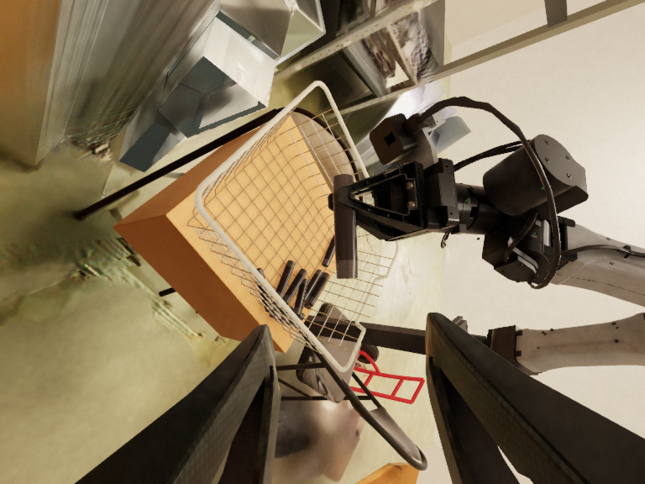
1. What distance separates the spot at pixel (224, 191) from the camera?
Roughly 63.5 centimetres.
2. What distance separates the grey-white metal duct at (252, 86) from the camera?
Roughly 71.8 centimetres.
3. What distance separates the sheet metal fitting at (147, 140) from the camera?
Roughly 120.4 centimetres.
